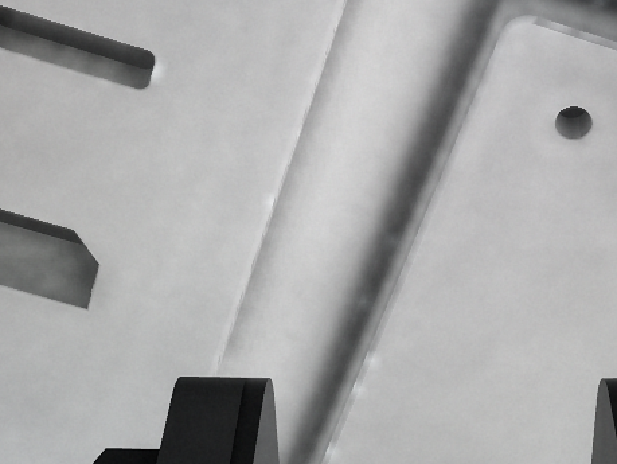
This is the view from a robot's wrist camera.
Distance of the spot at pixel <557, 34> from the lens? The camera is 15.2 cm from the spot at pixel <557, 34>.
From the camera's point of view, is the spot at pixel <598, 253> more than 40 cm away? Answer yes or no. No.
Check the photo: how much farther is the spot at pixel <387, 390> than the spot at pixel <278, 53>? Roughly 2.4 cm.
Please give distance of the spot at pixel <387, 390> from the spot at pixel <557, 34>. It comes to 5.0 cm.
Please report the distance between the lens and the spot at pixel <330, 73>. The depth is 16.6 cm.
